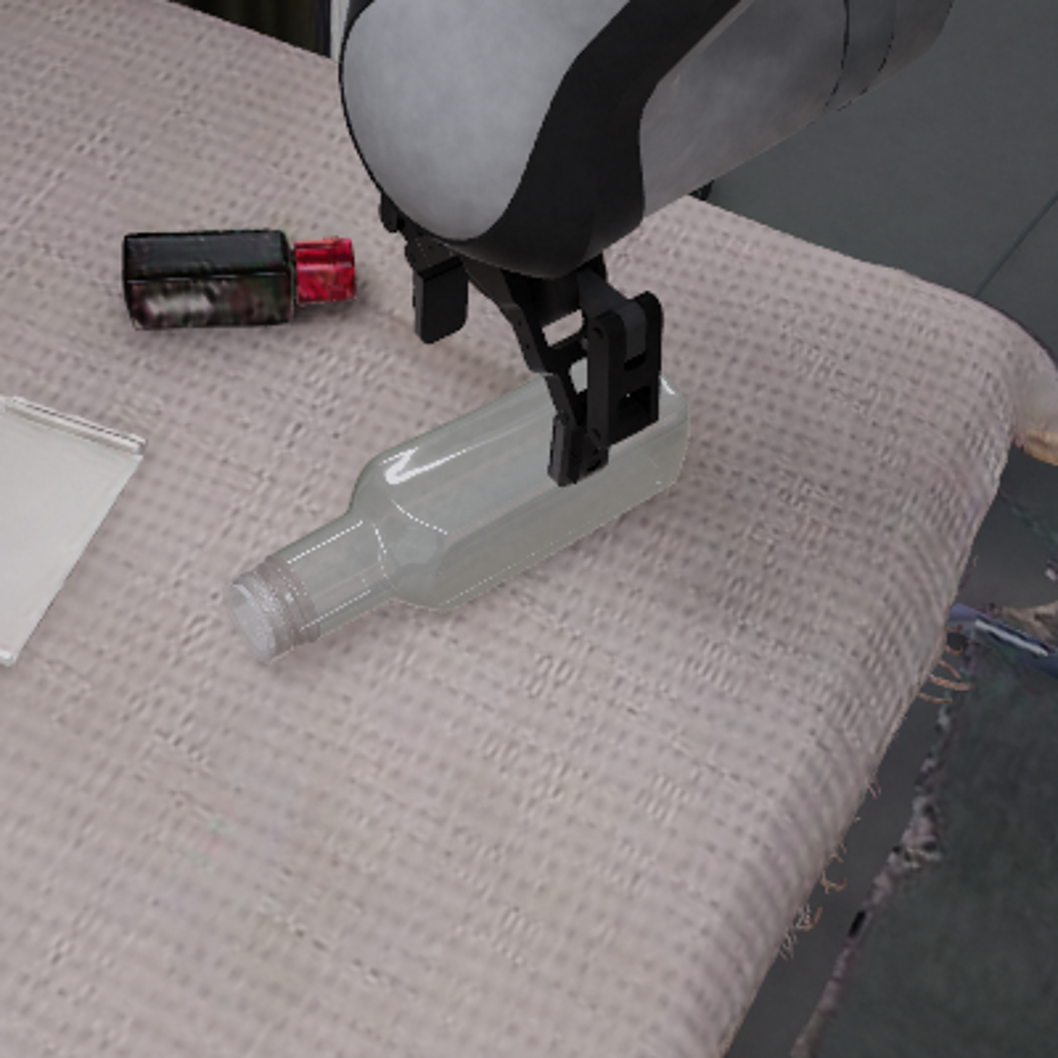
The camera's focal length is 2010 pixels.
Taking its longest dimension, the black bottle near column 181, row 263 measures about 7.9 cm.
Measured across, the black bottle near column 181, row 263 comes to 4.5 cm.
